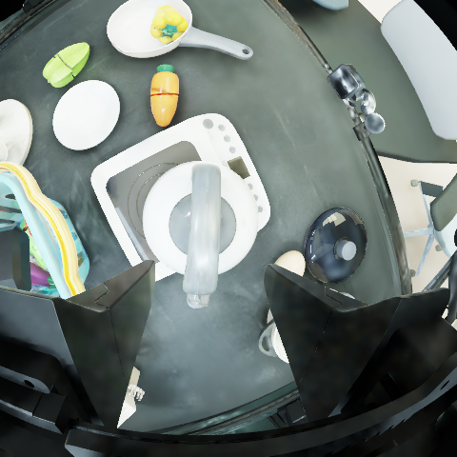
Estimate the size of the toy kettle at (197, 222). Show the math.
Real size ≈ 11.0 cm
Endpoints: (165, 265), (235, 173)
Size in pixels = sqrt((235 - 165)^2 + (265 - 173)^2) = 116 px
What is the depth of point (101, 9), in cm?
25.2
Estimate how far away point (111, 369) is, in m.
0.057
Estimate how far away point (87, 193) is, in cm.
29.5
